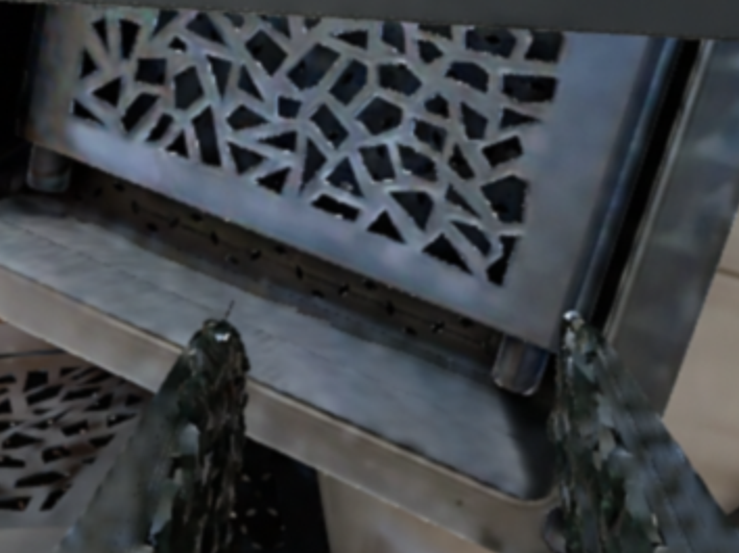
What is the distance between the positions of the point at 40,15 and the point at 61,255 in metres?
0.12

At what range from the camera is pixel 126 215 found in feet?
1.45

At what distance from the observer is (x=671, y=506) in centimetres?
8.5

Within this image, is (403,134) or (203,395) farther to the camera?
(403,134)

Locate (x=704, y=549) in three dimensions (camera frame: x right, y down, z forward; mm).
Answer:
(30, 24, 80)

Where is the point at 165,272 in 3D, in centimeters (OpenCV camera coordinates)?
(-9.9, -0.3, 42.0)

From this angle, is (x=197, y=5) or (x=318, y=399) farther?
(x=318, y=399)

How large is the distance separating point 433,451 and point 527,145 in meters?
0.12

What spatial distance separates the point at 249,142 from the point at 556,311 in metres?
0.15

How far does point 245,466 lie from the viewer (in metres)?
0.56

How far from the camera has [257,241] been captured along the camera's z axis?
41.6 centimetres

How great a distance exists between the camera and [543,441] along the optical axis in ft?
1.19

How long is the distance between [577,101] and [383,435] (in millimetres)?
147

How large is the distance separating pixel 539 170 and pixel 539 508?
123 mm

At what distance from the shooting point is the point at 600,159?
0.32m

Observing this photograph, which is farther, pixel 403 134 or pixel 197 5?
pixel 403 134

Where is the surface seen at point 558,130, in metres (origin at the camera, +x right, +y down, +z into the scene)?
(0.073, -0.057, 0.324)

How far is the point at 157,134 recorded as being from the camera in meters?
0.42

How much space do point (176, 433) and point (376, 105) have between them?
0.30 metres

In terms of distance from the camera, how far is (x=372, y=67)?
13.60 inches

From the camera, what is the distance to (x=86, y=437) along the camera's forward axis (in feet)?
1.21
